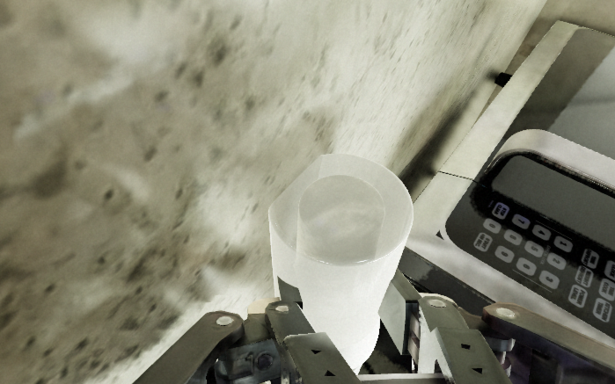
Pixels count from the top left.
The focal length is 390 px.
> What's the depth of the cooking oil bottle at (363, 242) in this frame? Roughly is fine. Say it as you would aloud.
Thirteen centimetres
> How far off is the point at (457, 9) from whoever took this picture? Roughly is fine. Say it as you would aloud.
Twenty-one centimetres
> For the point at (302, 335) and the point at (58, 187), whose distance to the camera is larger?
The point at (302, 335)
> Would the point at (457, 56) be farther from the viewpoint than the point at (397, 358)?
Nope
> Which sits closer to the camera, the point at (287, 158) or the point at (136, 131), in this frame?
The point at (136, 131)
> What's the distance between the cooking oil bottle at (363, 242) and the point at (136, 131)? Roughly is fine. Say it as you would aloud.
Eight centimetres
